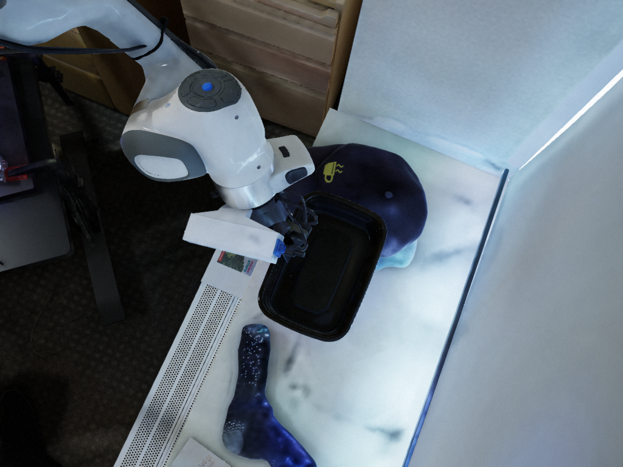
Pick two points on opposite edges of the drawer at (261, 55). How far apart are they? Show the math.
Actual size ≈ 39.2 cm
Edge pixels: (188, 33), (330, 77)
Apparent size = √((330 − 188)² + (77 − 33)²) = 149 px
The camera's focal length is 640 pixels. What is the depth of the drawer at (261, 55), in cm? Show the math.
Depth = focal length × actual size ÷ apparent size = 640 × 39.2 ÷ 149 = 168.4 cm
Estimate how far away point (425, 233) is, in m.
1.198
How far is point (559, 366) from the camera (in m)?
0.639
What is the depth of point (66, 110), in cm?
205.3
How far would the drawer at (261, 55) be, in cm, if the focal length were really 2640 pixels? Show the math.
Depth = focal length × actual size ÷ apparent size = 2640 × 39.2 ÷ 149 = 694.6 cm
